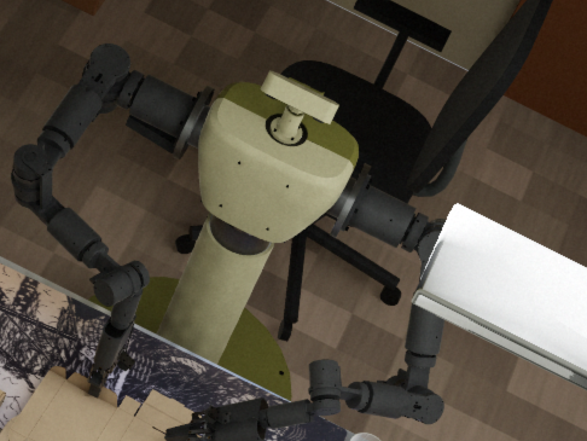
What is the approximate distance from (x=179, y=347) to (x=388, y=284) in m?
1.311

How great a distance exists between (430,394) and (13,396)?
2.833 ft

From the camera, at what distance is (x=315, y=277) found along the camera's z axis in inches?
233.46

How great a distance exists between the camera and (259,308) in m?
5.792

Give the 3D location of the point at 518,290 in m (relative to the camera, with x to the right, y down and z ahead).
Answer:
(0.308, 0.096, 2.929)

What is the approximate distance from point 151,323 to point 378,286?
997mm

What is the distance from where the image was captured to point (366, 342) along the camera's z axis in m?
5.833

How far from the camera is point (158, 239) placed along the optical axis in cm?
583.9

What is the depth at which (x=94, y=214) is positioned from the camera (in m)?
5.827

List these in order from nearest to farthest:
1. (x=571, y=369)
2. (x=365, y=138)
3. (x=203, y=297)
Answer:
(x=571, y=369) → (x=203, y=297) → (x=365, y=138)

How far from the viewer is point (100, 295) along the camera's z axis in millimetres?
4187

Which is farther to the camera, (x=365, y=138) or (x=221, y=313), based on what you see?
(x=365, y=138)

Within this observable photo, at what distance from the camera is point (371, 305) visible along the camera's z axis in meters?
5.928

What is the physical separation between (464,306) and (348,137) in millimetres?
1588

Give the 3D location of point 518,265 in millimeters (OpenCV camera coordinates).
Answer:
(312, 62, 2960)

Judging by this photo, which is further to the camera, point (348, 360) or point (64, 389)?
point (348, 360)

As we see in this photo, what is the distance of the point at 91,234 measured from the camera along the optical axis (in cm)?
422.9
